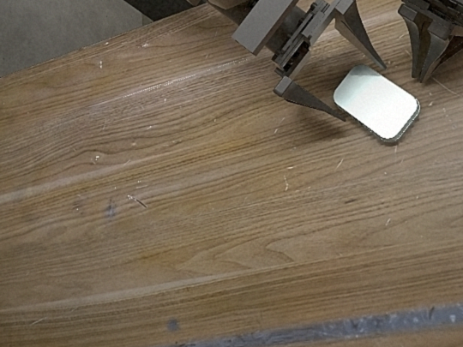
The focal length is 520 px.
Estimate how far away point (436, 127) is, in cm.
59.6
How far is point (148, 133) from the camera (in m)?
0.755
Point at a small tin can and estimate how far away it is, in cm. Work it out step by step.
Pixel: (355, 96)
Edge pixels: (343, 78), (409, 127)
Size in pixels = sqrt((409 - 343)^2 + (127 - 78)^2) = 82 px
True size ≈ 9.8 cm
Depth = focal length * true size / size in pixels = 520 * 9.8 / 82 = 62.1 cm
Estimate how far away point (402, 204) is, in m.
0.587
